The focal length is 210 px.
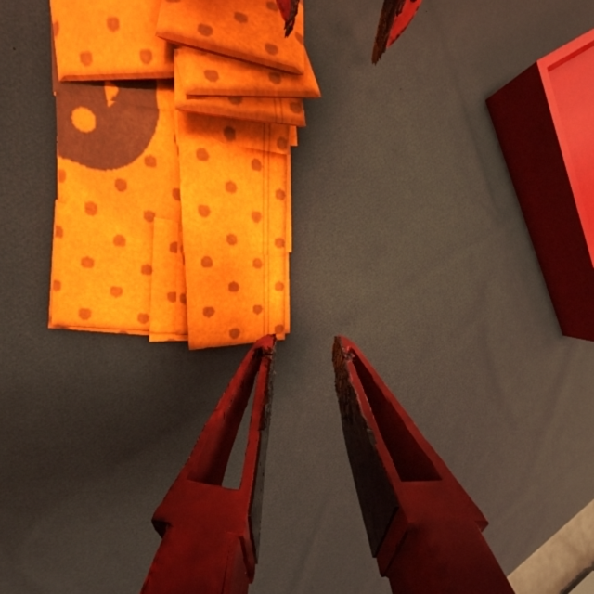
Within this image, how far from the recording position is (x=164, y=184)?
14.7 cm

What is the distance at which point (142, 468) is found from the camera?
17.9 centimetres

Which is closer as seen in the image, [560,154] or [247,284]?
[247,284]

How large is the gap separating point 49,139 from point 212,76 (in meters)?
0.128

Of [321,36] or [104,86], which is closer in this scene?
[104,86]

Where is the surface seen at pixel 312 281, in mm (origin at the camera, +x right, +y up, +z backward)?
(14, 14, -191)

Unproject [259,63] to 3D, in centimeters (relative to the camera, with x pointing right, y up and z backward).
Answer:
(-2.2, 13.4, -12.0)

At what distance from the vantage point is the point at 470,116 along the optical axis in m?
0.205

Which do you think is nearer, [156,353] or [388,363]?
[156,353]

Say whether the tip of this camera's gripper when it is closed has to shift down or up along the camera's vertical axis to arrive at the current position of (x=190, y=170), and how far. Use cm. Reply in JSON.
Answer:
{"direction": "up", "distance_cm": 10.9}

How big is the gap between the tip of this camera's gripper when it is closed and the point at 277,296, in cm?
7.9

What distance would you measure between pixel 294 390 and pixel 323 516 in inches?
5.75

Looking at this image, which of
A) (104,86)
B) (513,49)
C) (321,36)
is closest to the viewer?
(104,86)

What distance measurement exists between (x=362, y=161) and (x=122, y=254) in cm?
20.9

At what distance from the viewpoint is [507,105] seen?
0.640ft

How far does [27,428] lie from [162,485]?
0.112 m

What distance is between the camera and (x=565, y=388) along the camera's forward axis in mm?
272

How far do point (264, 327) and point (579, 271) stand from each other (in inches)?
12.69

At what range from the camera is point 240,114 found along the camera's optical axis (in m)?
0.121

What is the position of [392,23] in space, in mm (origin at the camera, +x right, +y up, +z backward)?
(32, 93, -71)

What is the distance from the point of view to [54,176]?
14.7cm

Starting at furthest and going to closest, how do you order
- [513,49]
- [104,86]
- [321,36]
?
1. [513,49]
2. [321,36]
3. [104,86]

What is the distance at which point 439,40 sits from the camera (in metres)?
0.191

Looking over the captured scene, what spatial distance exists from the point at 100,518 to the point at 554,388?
0.508m

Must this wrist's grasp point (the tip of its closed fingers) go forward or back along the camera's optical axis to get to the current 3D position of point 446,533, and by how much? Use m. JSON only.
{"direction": "back", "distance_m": 0.066}

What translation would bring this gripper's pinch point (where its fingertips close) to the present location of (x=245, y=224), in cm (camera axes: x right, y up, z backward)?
(-4.2, 7.8, -5.5)

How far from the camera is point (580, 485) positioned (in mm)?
299
